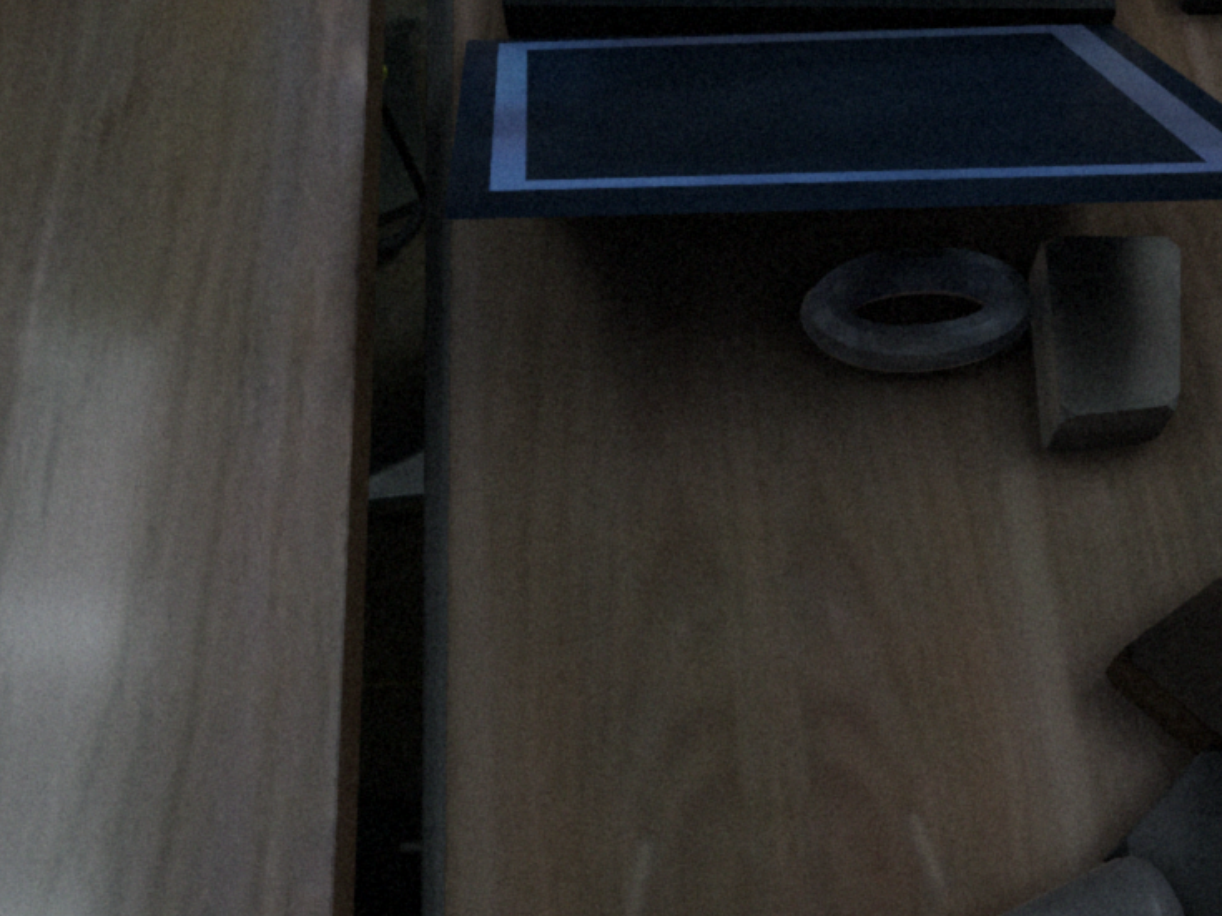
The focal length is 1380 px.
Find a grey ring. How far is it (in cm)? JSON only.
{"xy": [998, 313], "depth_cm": 48.7}
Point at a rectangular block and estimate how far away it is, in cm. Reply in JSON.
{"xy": [1094, 394], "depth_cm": 46.1}
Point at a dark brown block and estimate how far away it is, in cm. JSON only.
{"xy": [1211, 695], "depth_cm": 42.4}
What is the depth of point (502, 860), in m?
0.420
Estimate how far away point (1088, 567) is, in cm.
46.8
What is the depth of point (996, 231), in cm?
52.4
